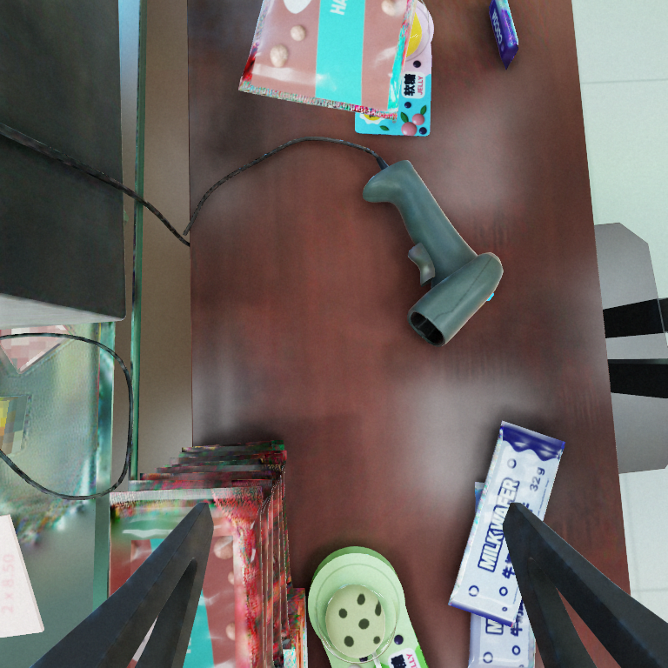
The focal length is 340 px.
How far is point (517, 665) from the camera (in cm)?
30.1
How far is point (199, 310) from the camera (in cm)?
33.5
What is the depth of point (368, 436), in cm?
32.5
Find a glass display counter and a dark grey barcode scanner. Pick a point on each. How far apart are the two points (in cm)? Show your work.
Glass display counter: at (76, 423), depth ≈ 22.4 cm
Dark grey barcode scanner: at (459, 273), depth ≈ 27.7 cm
Difference in the image plane ≈ 28.9 cm
Depth difference = 27.7 - 22.4 = 5.3 cm
Distance = sqrt(difference in the image plane^2 + depth difference^2) = sqrt(28.9^2 + 5.3^2) = 29.4 cm
